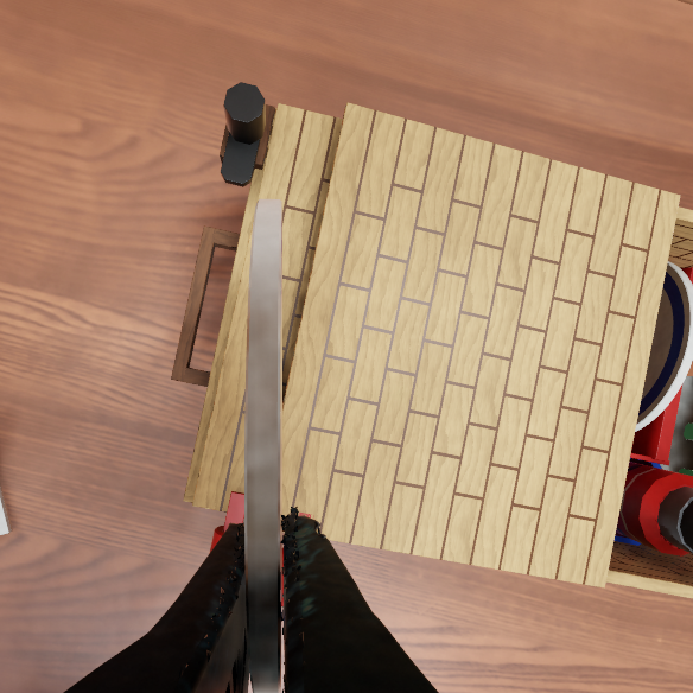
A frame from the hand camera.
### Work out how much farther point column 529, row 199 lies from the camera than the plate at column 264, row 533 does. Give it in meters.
0.173 meters

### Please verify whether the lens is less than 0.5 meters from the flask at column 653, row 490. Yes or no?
yes

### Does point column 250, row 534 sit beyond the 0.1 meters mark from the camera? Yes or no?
no

